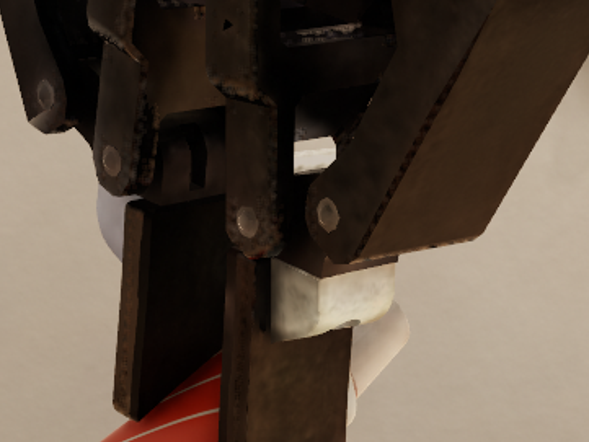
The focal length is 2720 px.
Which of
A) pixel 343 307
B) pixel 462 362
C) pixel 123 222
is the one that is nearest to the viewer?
pixel 343 307

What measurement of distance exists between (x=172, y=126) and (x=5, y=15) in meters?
0.04

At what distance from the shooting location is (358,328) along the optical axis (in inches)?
17.85

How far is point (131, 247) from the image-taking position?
44.2cm

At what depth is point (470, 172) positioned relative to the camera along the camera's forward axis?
0.40 m

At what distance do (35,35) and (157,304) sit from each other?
0.161ft

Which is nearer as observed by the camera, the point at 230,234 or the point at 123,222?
the point at 230,234

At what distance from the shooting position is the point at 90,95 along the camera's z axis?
0.45 meters

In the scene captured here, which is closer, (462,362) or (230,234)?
(230,234)

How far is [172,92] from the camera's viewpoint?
43.3 centimetres

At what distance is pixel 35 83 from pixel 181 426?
2.44 inches

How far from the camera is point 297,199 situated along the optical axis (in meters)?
0.41

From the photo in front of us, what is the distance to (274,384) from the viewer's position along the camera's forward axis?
427 millimetres

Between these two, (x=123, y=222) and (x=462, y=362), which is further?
(x=462, y=362)

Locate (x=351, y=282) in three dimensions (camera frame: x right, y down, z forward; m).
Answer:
(0.009, 0.009, 0.415)

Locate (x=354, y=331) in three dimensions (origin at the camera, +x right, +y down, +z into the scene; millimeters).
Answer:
(10, 18, 453)

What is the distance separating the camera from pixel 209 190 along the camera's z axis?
44.6cm

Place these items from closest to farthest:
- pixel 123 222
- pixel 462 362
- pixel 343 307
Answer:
pixel 343 307, pixel 123 222, pixel 462 362

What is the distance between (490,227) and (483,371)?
8.2 cm

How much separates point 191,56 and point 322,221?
0.05 metres

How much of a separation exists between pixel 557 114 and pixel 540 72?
37.71 inches

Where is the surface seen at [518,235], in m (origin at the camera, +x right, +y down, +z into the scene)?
(0.112, 0.007, 1.365)

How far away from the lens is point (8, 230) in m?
1.34
